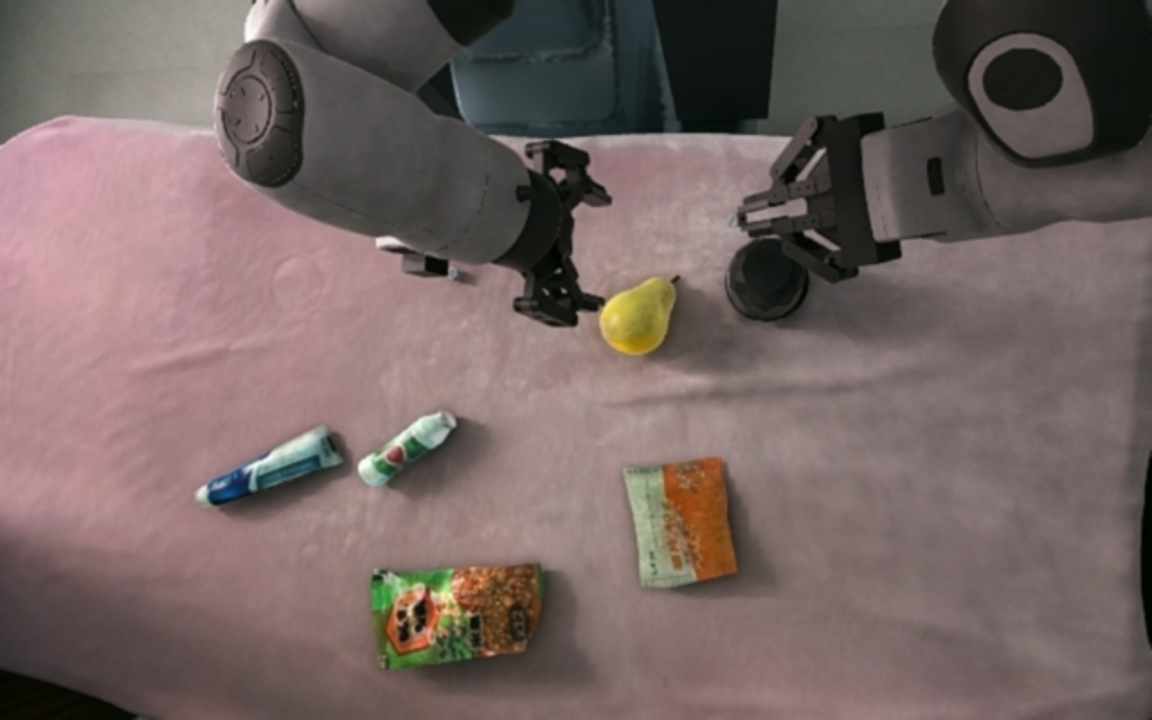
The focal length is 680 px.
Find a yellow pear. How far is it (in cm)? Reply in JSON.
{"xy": [641, 326], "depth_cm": 67.2}
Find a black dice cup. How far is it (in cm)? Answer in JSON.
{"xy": [753, 265], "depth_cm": 64.6}
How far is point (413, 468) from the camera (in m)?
0.78
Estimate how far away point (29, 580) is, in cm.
89.3
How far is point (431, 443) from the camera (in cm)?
75.3
